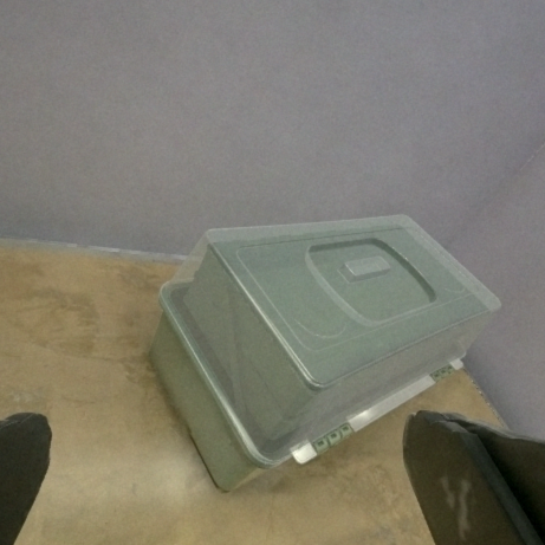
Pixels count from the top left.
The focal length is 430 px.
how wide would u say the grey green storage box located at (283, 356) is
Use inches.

9.8 in.

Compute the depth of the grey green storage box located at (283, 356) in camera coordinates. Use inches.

14.0 in.

